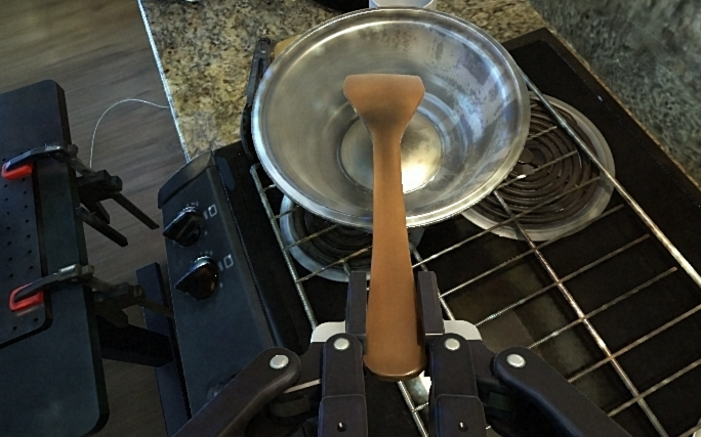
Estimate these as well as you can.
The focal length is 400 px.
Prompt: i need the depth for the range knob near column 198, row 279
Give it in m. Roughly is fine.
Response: roughly 0.49 m

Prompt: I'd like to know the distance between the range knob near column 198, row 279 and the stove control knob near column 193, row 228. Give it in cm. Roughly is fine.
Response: roughly 7 cm

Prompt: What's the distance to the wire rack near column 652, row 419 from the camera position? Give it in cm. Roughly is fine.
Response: roughly 36 cm

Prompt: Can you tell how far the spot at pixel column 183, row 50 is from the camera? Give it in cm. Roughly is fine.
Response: roughly 68 cm

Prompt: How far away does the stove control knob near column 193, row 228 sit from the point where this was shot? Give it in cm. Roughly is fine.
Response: roughly 53 cm

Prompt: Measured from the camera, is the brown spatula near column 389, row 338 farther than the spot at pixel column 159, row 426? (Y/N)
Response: N

